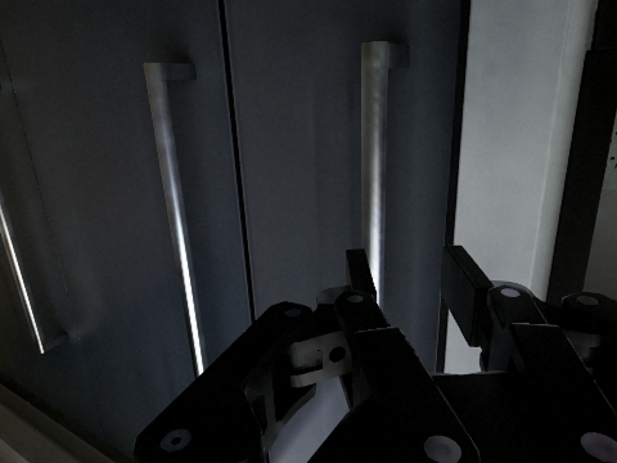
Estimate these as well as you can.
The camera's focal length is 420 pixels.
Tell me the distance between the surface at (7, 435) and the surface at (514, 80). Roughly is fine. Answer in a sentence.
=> The distance from the surface at (7, 435) to the surface at (514, 80) is 32 inches.
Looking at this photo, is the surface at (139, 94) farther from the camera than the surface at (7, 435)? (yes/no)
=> No
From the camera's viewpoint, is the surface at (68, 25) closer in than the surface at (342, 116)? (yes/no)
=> No
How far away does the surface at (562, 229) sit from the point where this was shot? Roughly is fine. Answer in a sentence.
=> The distance between the lens and the surface at (562, 229) is 18 inches.
